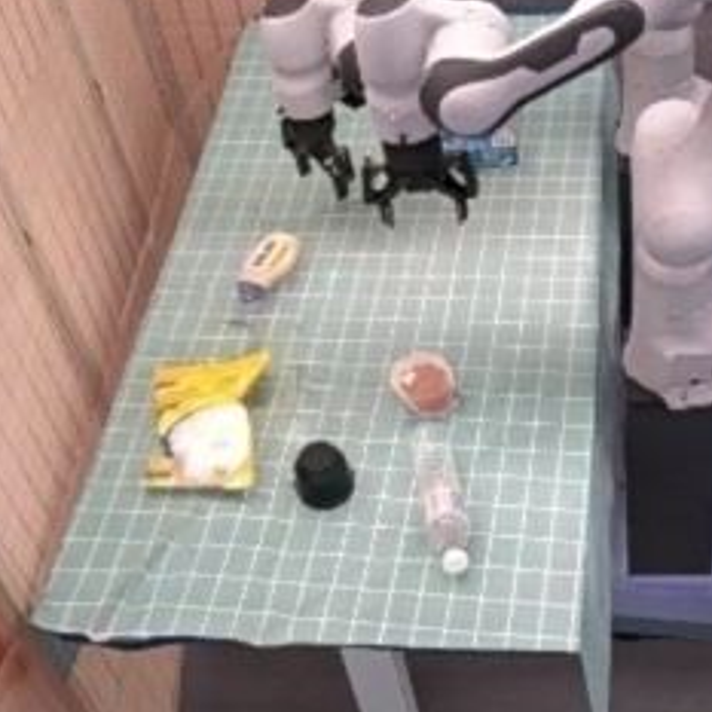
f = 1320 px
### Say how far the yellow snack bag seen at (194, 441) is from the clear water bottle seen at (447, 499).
The yellow snack bag seen at (194, 441) and the clear water bottle seen at (447, 499) are 0.38 m apart.

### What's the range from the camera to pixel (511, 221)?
Pixel (511, 221) appears at a camera distance of 2.12 m.

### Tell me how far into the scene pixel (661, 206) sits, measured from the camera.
Along the camera's viewing axis, pixel (661, 206) is 1.54 m out.

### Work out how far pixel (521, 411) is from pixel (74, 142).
The distance of pixel (521, 411) from pixel (74, 142) is about 0.89 m.

